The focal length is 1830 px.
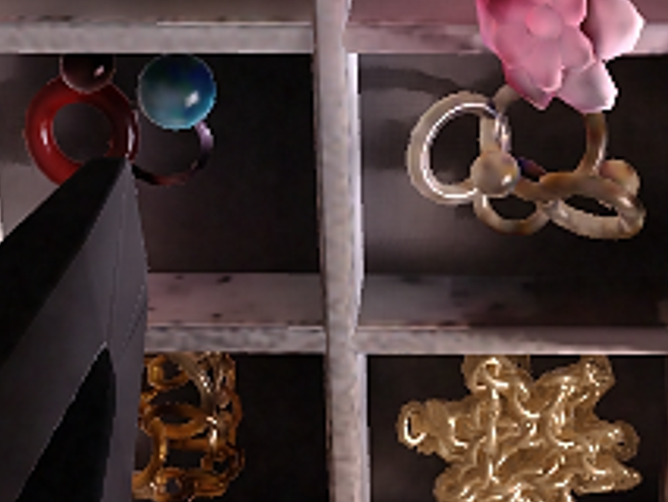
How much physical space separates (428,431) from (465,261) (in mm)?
27

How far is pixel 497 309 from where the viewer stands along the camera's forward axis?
0.266 m

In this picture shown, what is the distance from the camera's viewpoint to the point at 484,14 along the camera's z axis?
0.238 metres

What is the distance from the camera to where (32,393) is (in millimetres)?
113

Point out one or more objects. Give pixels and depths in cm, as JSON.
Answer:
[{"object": "gold chain jewelry", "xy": [490, 462], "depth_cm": 27.8}]

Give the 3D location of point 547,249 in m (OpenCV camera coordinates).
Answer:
(0.032, 0.000, 0.272)

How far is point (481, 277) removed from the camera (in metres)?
0.274

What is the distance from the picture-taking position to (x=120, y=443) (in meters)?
0.136

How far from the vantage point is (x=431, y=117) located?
25.4cm

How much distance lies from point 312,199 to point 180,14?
0.039 m

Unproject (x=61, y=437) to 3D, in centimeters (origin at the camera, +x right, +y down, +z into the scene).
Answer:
(-1.9, 1.3, 13.3)

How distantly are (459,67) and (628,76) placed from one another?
0.95 inches

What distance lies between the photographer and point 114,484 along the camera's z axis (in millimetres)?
135

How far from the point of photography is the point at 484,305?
26.7 cm
